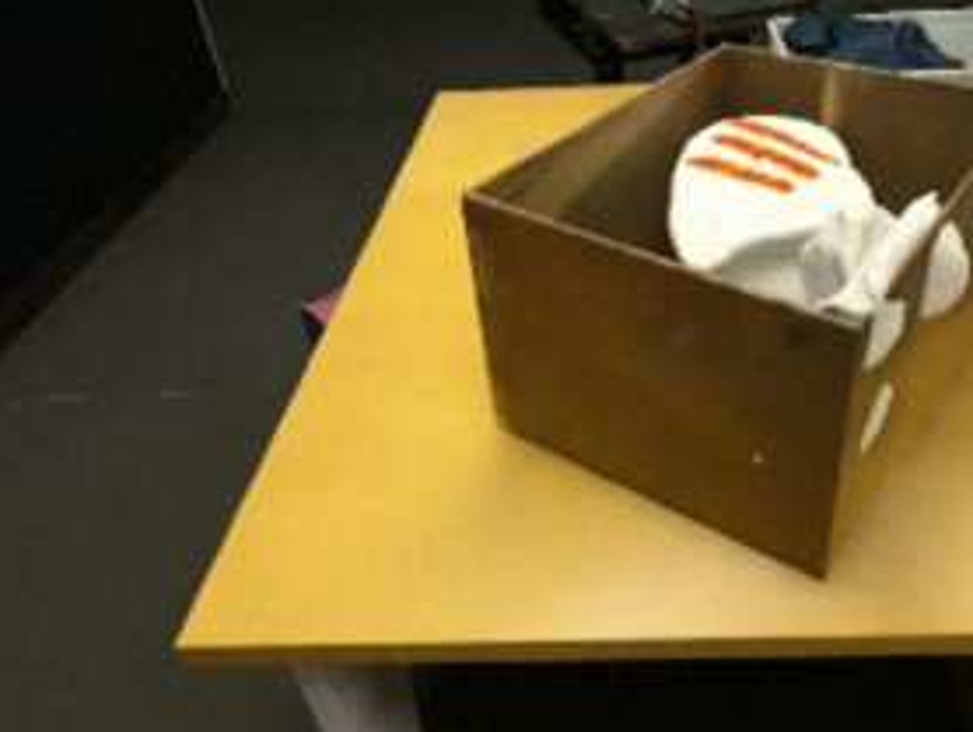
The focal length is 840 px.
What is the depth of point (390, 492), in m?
0.814
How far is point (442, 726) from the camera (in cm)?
140.7
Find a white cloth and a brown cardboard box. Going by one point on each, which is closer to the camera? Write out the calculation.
White cloth: pixel (897, 250), depth ≈ 60.4 cm
Brown cardboard box: pixel (561, 373), depth ≈ 76.4 cm
Compare the depths: 60.4 < 76.4
Answer: white cloth
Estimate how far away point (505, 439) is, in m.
0.866
